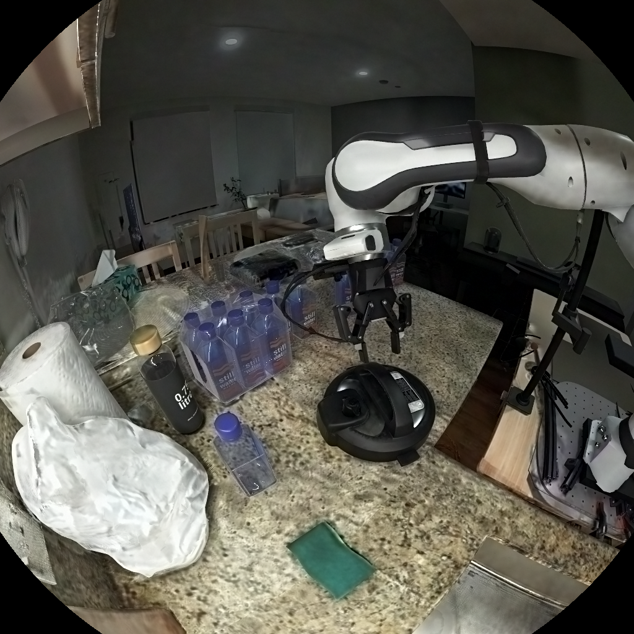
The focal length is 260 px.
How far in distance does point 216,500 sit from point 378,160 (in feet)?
1.762

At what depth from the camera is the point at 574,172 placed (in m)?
0.152

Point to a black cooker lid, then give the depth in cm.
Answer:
[407, 407], 40.7 cm

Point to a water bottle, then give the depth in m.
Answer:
(249, 455), 0.297 m

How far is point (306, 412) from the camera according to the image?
1.672 ft

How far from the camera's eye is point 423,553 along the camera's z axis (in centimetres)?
25.6

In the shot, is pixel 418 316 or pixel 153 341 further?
pixel 418 316

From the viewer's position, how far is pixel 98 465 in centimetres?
20.7

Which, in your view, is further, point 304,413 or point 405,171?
point 304,413

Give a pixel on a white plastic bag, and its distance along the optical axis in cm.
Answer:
(146, 501), 22.2 cm

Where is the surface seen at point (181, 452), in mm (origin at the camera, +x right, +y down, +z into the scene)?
(-204, 204, 323)

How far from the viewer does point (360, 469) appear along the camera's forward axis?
0.397 metres

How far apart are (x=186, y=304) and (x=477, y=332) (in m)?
0.843

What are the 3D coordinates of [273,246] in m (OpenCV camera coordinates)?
(-0.172, -0.284, 1.021)

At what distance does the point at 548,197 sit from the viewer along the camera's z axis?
196 mm

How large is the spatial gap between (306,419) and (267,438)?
0.085 metres

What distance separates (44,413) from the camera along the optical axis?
0.585ft

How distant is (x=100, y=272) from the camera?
23.08 inches

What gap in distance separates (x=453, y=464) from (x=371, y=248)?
0.401 m

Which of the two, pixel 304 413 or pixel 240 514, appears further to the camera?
pixel 304 413
